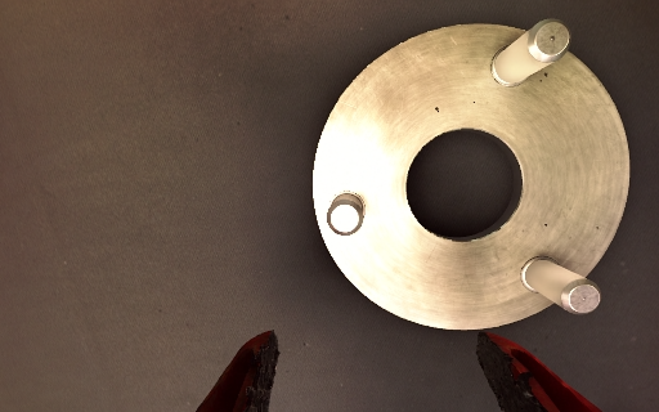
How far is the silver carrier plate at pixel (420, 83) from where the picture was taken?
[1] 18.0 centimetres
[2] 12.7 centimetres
2
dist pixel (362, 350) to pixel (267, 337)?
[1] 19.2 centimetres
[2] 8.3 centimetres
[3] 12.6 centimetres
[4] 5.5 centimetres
2
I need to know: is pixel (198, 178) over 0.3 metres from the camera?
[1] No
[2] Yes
1
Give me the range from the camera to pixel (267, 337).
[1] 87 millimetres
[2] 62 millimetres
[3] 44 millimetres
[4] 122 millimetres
1
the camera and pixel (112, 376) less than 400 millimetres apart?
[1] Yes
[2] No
1
